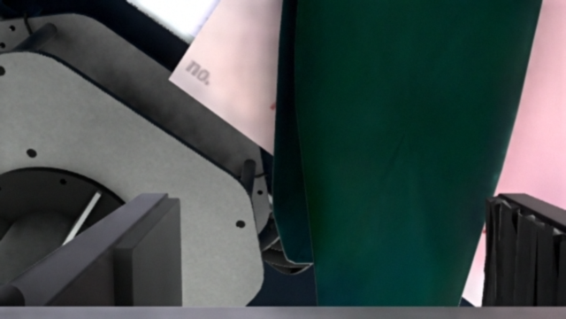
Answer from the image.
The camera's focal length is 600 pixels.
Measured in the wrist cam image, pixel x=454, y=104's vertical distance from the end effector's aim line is 34 millimetres up.
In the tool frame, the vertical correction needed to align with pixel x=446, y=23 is 59 millimetres up.
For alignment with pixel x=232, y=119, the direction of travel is left.
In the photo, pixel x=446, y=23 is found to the right of the gripper.
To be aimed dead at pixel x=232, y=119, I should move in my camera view up.
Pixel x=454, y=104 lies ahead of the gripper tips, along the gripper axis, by 58 millimetres.
